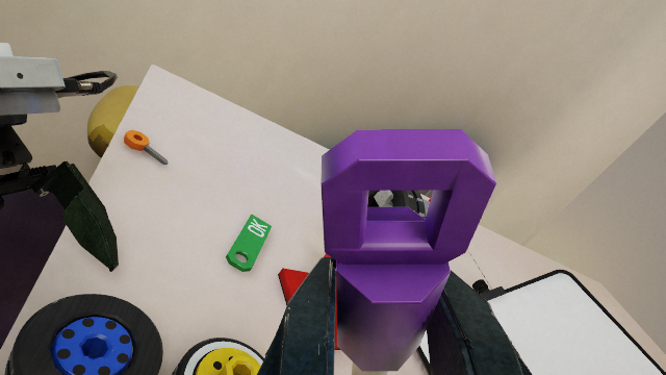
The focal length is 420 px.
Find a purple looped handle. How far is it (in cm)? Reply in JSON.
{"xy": [382, 332], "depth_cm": 8.1}
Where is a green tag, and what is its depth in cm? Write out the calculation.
Position in the image: (253, 239)
Opposite edges: (237, 237), (260, 250)
Size in pixels = sqrt((260 - 237)^2 + (250 - 237)^2) = 26 px
Actual size: about 2.6 cm
Depth = focal length * actual size / size in pixels = 420 * 2.6 / 26 = 42.0 cm
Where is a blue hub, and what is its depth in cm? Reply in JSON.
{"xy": [90, 345], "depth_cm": 23.4}
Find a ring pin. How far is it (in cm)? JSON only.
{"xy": [138, 141], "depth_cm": 43.9}
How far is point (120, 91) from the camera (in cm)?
112.8
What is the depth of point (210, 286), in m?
0.35
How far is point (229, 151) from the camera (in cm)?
54.6
